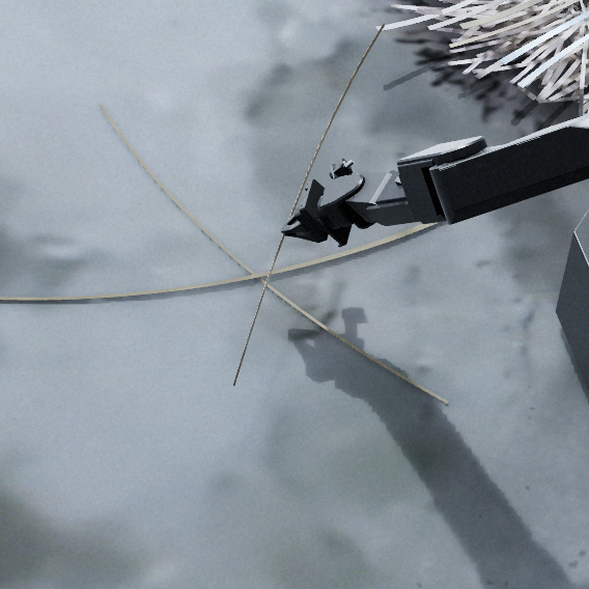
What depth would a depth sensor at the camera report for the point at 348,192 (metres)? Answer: roughly 3.97 metres
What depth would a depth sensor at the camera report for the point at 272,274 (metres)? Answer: roughly 4.25 metres
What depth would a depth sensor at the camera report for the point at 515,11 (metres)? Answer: roughly 4.53 metres
